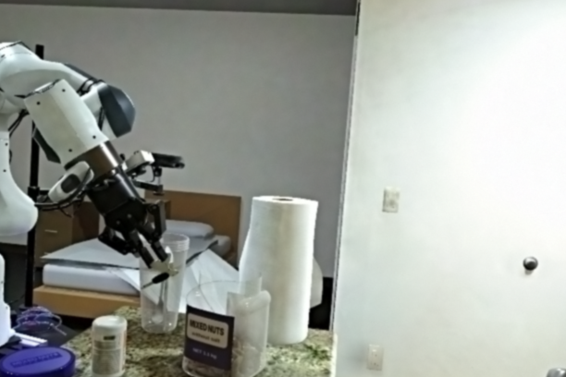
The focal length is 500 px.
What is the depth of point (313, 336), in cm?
103.9
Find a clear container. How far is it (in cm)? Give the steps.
Pixel: (228, 318)
Edges: (185, 322), (267, 328)
Apparent span = √((267 - 185)² + (328 - 322)²) = 82 px
True span ≈ 13.8 cm
Distance from the camera = focal length · true span / apparent span = 500 · 13.8 / 82 = 84.1 cm
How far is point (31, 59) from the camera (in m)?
1.022
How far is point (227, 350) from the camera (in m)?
0.778
